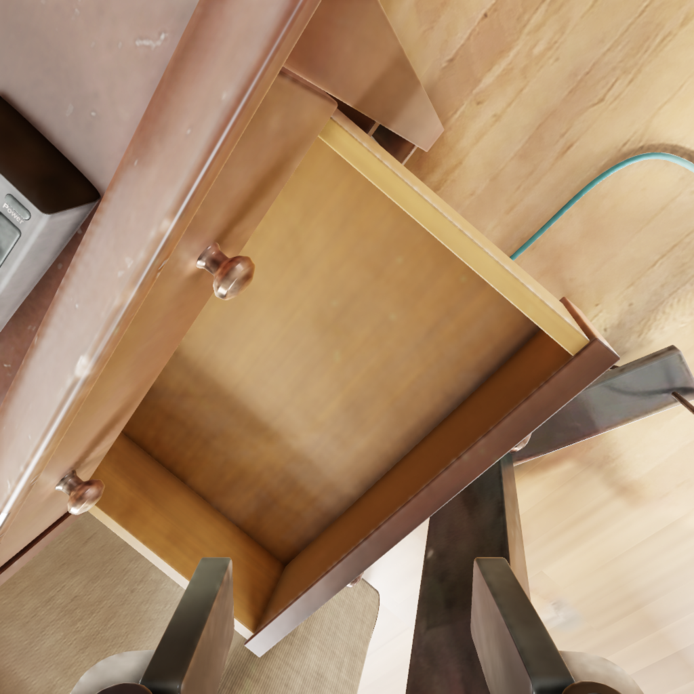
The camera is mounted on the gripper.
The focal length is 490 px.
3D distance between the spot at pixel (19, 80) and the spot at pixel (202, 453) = 14 in
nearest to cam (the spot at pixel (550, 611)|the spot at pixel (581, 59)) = The spot at pixel (581, 59)
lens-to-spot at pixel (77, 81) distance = 6 in
